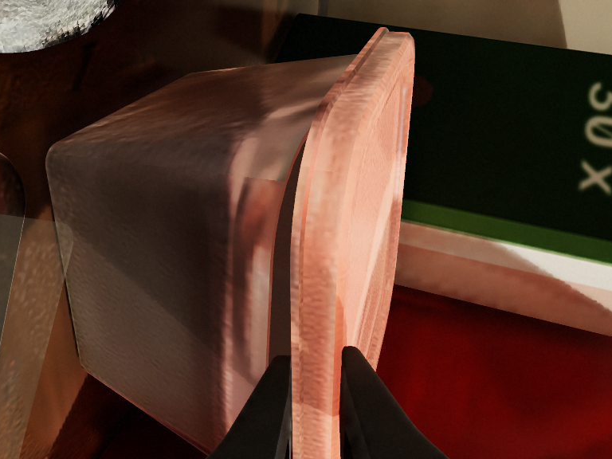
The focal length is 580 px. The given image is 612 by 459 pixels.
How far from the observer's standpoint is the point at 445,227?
0.672ft

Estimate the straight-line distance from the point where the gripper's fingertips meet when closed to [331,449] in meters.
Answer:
0.02

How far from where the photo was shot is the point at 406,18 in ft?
1.02

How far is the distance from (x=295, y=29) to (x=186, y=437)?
0.620 ft

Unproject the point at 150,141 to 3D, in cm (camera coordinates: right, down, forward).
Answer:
(-3.2, -1.8, 11.9)

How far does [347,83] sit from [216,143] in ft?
0.09

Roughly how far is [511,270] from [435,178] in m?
0.04

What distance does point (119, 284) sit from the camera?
0.432 feet

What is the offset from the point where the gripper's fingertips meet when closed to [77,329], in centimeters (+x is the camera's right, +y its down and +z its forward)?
(-6.1, -0.3, 3.7)

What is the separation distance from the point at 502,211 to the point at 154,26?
0.426ft

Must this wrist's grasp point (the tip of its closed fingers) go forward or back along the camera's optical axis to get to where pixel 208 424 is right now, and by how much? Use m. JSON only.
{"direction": "forward", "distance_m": 0.021}

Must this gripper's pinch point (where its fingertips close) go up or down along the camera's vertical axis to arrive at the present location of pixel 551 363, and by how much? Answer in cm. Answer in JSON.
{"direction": "down", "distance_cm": 2.4}

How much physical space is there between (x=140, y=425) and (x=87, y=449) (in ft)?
0.06

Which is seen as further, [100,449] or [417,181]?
[417,181]

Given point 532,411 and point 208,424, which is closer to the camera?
point 208,424

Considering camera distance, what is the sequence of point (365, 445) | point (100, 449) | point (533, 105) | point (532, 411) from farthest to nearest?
1. point (533, 105)
2. point (532, 411)
3. point (100, 449)
4. point (365, 445)

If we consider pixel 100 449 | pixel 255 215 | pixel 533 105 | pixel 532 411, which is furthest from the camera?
pixel 533 105

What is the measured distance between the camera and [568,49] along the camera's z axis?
0.24 metres

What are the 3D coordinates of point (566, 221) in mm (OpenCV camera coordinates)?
(90, -3, 201)

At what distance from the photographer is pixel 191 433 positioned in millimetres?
141

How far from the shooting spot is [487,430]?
0.651ft

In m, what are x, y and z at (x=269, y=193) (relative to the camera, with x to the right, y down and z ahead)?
(-0.006, -0.006, 0.101)

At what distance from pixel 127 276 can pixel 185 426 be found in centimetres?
4.1

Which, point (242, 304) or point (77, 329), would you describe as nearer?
point (242, 304)

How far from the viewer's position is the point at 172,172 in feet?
0.36

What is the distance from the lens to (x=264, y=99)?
0.13 meters

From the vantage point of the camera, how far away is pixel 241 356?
11.8cm
